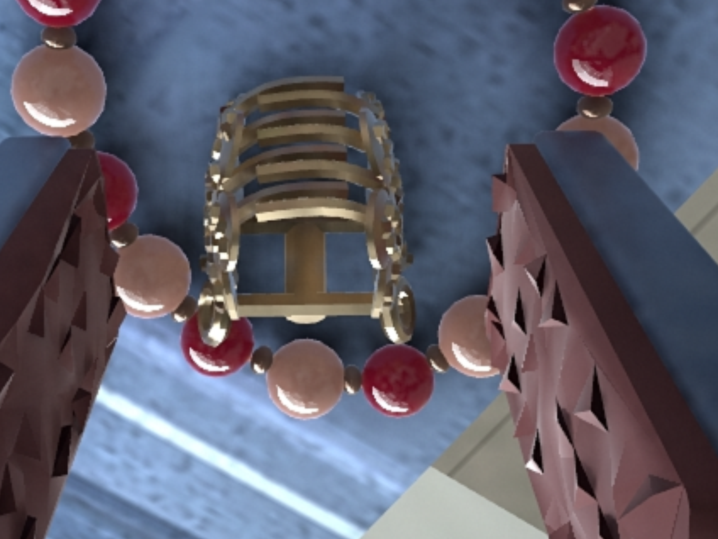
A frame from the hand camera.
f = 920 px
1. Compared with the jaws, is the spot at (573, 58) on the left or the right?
right
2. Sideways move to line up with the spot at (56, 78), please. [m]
left: 0.021
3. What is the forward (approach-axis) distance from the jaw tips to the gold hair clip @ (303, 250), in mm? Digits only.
11
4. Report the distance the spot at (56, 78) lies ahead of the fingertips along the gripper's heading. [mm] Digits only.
10
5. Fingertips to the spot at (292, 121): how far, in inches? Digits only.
0.4
